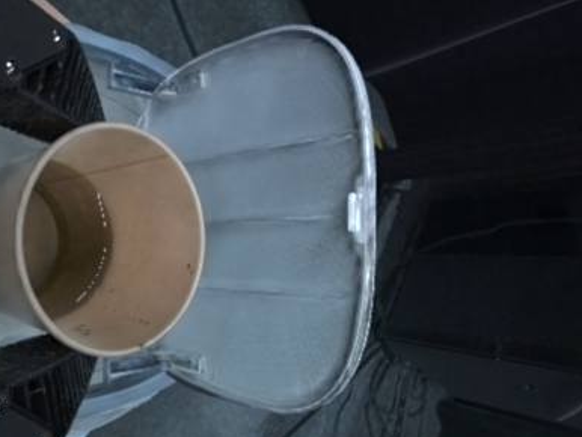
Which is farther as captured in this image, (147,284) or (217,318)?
(217,318)

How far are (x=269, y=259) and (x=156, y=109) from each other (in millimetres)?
117

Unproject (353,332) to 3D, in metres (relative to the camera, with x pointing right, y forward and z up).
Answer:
(0.024, 0.187, -0.044)

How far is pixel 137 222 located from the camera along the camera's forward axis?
0.201 metres

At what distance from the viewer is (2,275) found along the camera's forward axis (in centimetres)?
13.8

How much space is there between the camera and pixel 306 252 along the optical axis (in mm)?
207

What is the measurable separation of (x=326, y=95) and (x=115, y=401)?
6.92 inches

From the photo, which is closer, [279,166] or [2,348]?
[2,348]

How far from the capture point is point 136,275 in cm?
19.7

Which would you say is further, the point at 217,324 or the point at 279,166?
the point at 217,324

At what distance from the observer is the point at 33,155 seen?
0.149 m

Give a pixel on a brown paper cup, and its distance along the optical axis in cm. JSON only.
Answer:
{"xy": [98, 204], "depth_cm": 20.2}

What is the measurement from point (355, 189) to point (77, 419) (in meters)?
0.180

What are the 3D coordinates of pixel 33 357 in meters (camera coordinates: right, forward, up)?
(-0.075, 0.143, -0.041)

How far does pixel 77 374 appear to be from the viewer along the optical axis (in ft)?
0.511

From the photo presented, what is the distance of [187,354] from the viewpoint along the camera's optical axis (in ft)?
0.826

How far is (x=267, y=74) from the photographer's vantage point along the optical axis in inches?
8.91

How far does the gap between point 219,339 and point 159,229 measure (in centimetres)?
7.1
